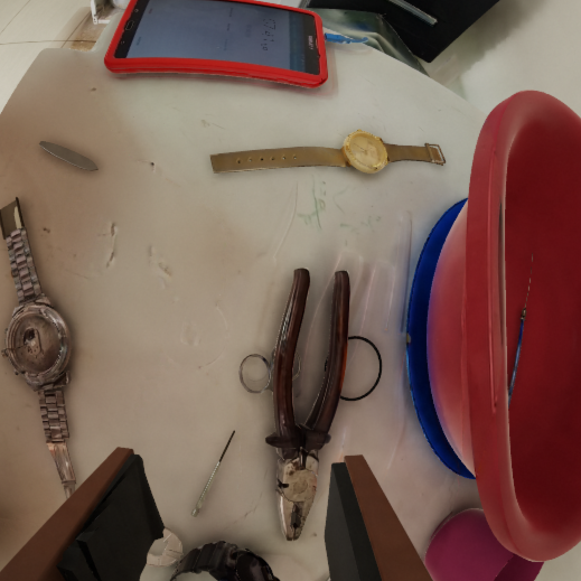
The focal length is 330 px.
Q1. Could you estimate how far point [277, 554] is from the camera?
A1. 7.6 inches

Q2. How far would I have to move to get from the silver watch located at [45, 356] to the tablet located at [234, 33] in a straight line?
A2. 11.4 inches

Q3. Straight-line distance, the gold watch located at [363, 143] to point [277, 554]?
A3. 13.1 inches

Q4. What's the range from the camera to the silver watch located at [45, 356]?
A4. 6.5 inches

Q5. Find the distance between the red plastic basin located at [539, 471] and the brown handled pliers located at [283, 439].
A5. 10.4 inches

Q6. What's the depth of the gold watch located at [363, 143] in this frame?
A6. 9.8 inches

